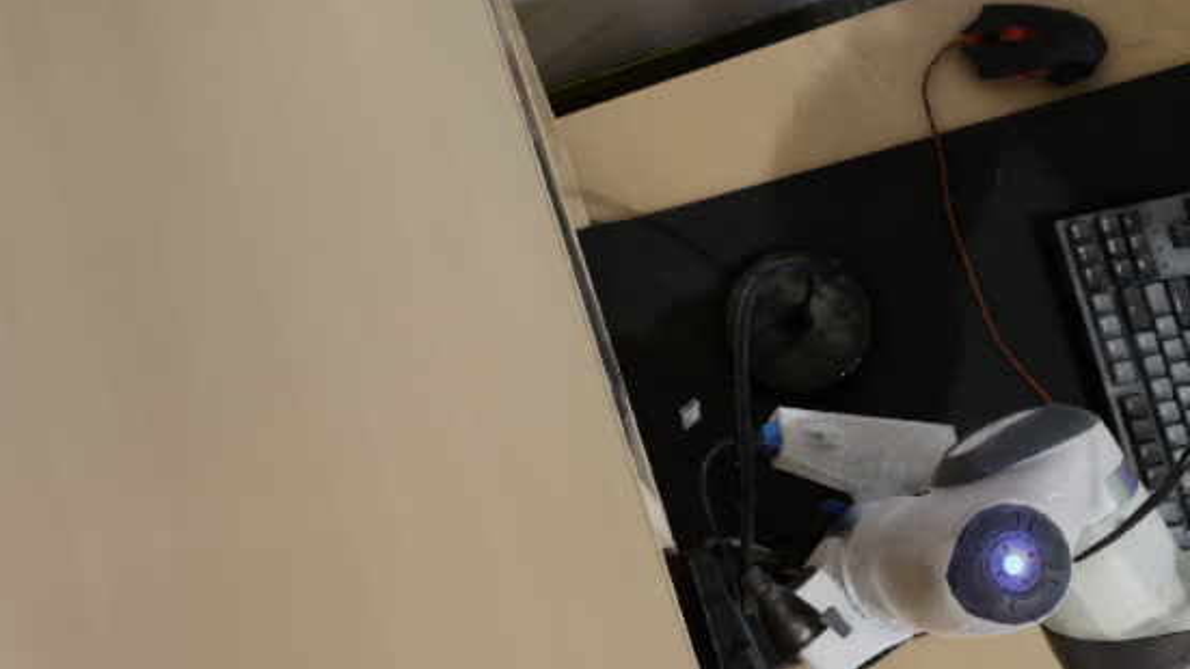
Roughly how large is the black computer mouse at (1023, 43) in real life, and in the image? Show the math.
Physical size ~ 11.8 cm
Edges: (963, 37), (1105, 52)
Size in pixels = sqrt((1105 - 963)**2 + (52 - 37)**2) = 143 px
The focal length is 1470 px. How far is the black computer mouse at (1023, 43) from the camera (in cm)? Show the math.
Distance from the camera = focal length * physical size / size in pixels = 1470 * 11.8 / 143 = 121.3 cm
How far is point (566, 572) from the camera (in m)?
0.489
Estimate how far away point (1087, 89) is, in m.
1.269
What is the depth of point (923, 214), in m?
1.263
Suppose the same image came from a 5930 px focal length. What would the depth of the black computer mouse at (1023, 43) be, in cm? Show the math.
Distance from the camera = focal length * physical size / size in pixels = 5930 * 11.8 / 143 = 489.3 cm
